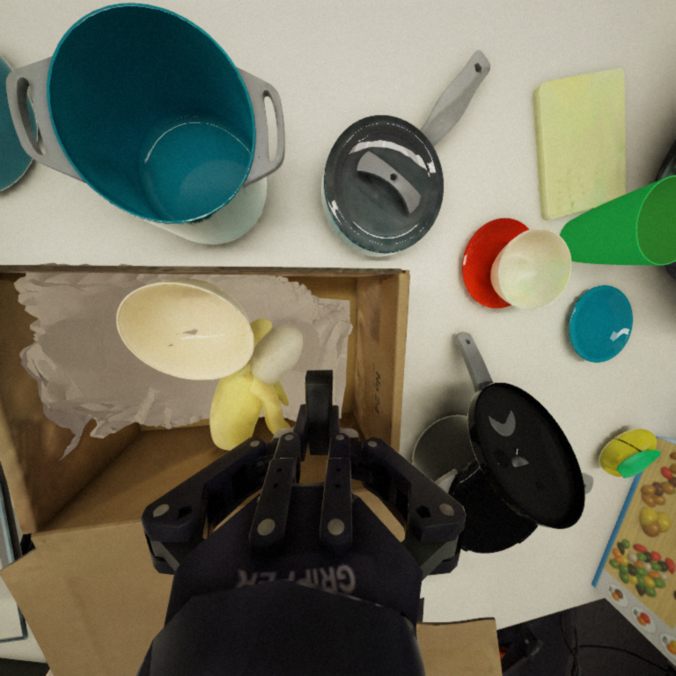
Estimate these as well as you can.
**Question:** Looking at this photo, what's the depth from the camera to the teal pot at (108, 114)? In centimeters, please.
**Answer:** 17.4 centimeters.

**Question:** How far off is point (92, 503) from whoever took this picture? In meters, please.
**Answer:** 0.170 meters.

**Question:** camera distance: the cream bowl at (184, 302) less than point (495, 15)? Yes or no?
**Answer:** Yes.

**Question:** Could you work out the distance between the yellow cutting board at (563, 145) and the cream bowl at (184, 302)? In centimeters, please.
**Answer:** 41.5 centimeters.

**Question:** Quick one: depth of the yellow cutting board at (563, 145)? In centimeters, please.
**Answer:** 27.2 centimeters.

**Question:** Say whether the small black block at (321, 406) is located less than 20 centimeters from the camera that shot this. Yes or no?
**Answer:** Yes.

